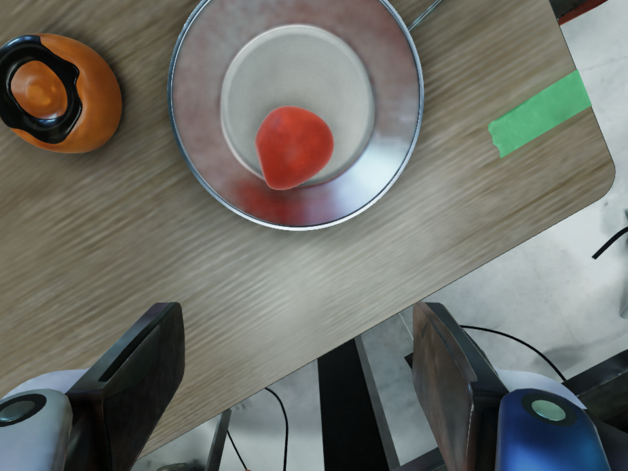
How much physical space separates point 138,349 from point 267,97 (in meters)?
0.177

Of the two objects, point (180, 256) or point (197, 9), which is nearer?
point (197, 9)

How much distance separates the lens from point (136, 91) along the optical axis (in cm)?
21.6

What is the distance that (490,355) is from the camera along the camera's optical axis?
1.064 meters

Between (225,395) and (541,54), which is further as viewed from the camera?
(225,395)

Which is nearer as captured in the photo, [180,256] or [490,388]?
[490,388]

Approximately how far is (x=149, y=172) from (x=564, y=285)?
1.137 m

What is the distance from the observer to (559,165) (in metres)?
0.231

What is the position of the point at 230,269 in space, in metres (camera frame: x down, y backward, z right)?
(0.023, -0.243, -0.055)

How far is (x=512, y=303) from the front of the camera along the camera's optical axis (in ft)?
3.368

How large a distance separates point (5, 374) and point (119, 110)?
0.676 feet

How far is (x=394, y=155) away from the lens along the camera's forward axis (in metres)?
0.209

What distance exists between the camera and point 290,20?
0.205 metres

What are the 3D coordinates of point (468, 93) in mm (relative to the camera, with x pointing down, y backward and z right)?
(-85, -220, 92)

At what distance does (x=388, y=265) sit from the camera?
24.5 cm

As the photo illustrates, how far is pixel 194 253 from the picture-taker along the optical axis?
240 mm

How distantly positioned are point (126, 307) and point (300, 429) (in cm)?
99.6
